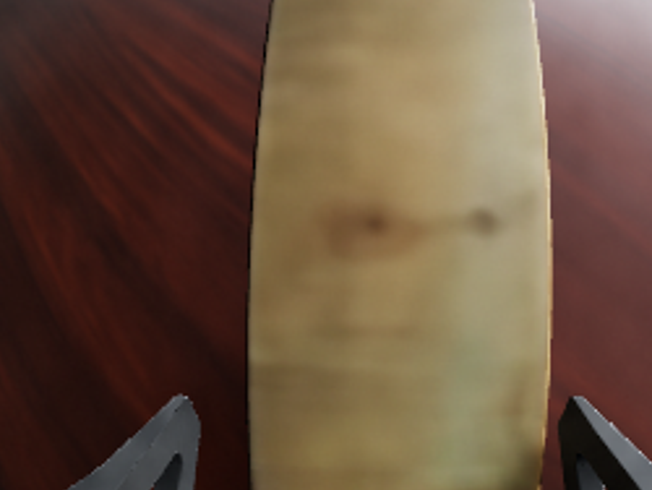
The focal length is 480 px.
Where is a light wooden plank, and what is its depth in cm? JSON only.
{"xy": [426, 256], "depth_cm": 11.9}
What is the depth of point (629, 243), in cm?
18.5
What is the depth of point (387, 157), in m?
0.122
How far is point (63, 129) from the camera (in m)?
0.214
